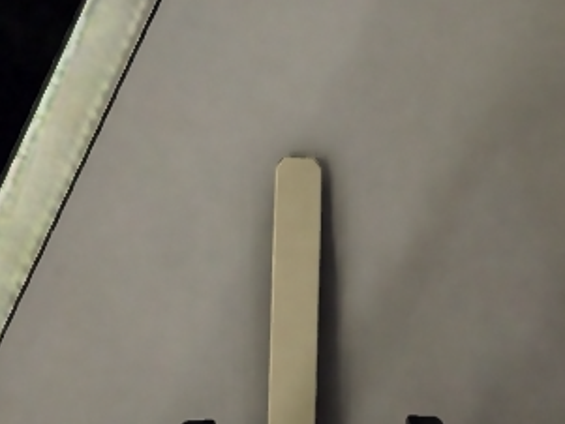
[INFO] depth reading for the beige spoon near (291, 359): 15.0 centimetres
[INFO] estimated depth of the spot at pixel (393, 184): 15.0 centimetres
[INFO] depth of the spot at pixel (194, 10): 14.4 centimetres
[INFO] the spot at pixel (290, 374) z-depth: 15.1 centimetres
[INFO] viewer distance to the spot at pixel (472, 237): 15.2 centimetres
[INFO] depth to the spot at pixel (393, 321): 15.7 centimetres
